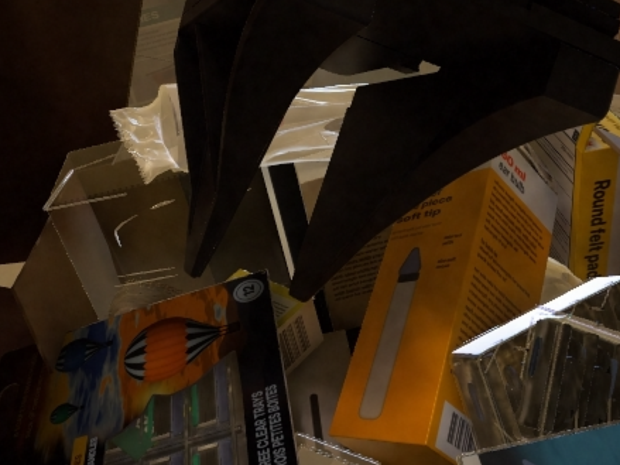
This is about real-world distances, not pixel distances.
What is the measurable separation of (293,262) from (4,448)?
0.17m

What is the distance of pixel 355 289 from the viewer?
0.34m

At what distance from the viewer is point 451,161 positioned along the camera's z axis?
0.20 meters

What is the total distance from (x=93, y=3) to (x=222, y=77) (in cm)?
16.1

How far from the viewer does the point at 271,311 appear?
0.935 ft

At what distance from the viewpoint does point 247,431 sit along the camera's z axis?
0.791 feet

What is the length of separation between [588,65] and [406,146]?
0.184 ft

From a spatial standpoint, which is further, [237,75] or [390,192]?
[390,192]

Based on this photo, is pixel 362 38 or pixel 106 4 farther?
pixel 106 4

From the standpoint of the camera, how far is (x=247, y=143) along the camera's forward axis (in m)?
0.18

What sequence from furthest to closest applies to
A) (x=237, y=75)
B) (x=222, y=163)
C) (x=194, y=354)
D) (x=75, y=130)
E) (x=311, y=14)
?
(x=75, y=130), (x=194, y=354), (x=222, y=163), (x=237, y=75), (x=311, y=14)

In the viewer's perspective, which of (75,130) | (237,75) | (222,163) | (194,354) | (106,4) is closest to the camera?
(237,75)

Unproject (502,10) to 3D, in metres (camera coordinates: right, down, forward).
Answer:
(0.040, -0.047, 0.150)

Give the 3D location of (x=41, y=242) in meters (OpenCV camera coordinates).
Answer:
(-0.118, 0.004, 0.300)

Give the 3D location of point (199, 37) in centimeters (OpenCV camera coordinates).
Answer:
(-3.2, -5.6, 20.2)

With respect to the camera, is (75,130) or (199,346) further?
(75,130)

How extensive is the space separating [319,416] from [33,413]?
116mm

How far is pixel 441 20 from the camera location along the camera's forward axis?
16.4cm

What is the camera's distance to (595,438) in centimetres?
19.8

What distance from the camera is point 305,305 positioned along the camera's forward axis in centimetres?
30.2

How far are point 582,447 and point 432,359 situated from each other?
54 mm

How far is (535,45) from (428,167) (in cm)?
4.5

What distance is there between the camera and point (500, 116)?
17.5cm
